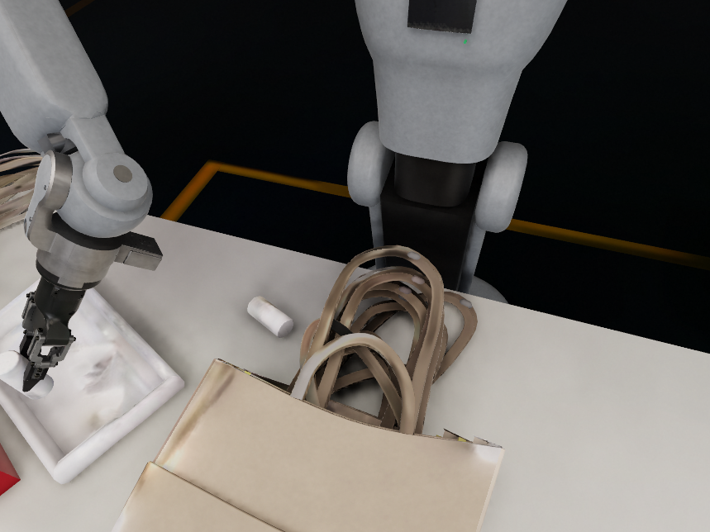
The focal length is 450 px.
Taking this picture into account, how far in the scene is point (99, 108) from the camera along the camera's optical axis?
1.548 ft

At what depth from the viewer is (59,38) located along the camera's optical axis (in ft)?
1.505

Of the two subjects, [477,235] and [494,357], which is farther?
[477,235]

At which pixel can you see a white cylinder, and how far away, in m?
(11, 368), 0.551 m

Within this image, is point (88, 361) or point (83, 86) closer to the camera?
point (83, 86)

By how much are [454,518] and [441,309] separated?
0.262m

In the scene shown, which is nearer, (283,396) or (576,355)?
(283,396)

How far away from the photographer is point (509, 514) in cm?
54.6

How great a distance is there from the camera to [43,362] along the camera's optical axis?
54.5 cm

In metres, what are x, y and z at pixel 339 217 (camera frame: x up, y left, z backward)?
(0.207, 0.068, -2.005)

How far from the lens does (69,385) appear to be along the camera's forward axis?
683mm

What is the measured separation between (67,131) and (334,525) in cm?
48.3

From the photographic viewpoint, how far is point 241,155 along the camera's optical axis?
233.2 centimetres

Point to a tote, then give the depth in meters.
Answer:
[293,513], 0.461 meters

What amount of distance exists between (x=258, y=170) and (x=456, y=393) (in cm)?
183.0

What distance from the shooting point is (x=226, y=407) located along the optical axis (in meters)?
0.539

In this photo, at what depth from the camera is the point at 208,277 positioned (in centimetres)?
81.6

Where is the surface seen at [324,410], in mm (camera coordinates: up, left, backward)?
(-175, 36, -530)

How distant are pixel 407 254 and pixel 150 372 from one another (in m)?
0.439
